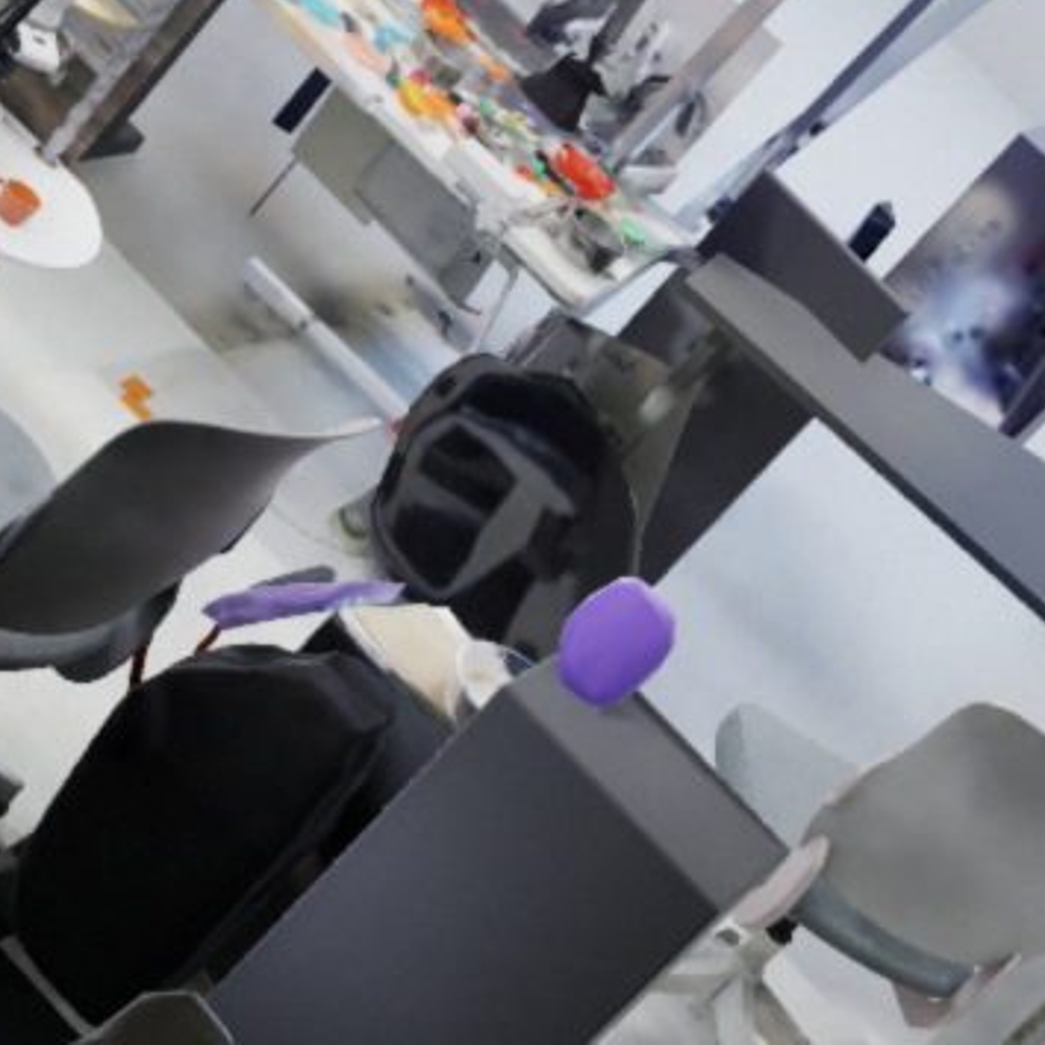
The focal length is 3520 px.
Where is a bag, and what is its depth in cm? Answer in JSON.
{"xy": [125, 919], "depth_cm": 444.8}
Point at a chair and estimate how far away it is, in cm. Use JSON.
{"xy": [958, 810], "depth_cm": 503.9}
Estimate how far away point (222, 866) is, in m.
4.375
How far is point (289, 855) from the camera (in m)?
4.431
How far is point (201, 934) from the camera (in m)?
4.430
